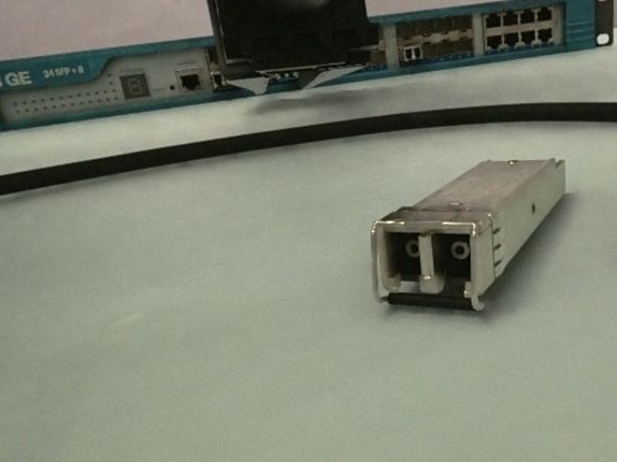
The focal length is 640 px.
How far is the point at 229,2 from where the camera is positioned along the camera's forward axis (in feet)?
1.073

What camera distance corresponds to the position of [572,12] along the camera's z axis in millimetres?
476

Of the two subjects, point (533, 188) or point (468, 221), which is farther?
point (533, 188)

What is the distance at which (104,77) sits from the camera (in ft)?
1.494

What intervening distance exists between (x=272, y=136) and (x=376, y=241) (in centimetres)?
15.0

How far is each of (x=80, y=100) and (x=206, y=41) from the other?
0.093 m

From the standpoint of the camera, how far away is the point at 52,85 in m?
0.453

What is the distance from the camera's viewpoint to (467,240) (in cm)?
7.8

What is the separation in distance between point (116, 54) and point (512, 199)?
0.407 metres

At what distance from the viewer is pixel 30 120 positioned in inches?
17.90

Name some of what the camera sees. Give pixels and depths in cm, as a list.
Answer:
- dark grey network switch [128, 88]: 45.9 cm

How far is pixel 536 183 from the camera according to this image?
9.9 cm

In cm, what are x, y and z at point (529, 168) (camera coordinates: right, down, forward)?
(3.7, -1.1, 10.5)

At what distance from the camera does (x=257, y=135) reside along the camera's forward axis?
0.225 metres

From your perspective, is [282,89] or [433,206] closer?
[433,206]

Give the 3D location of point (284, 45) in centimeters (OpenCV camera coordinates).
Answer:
(-1.1, -9.3, 33.3)

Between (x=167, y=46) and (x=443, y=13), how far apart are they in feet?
0.635

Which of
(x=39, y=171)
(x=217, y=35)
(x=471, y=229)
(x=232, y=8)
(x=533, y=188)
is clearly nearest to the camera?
(x=471, y=229)
